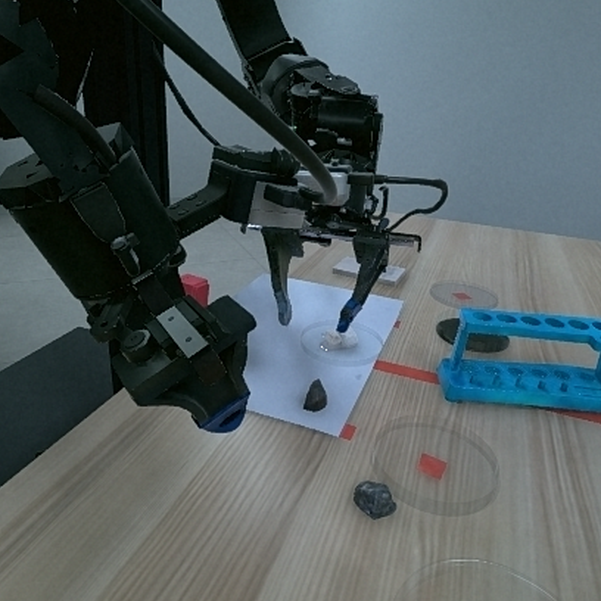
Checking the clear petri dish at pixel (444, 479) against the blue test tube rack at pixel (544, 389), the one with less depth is the clear petri dish.
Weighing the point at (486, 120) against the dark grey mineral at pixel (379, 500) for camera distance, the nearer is the dark grey mineral at pixel (379, 500).
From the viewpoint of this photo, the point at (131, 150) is 21 centimetres away.
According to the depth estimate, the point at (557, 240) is 97 centimetres from the camera.
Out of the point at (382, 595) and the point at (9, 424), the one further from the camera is the point at (9, 424).
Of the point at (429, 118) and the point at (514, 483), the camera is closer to the point at (514, 483).
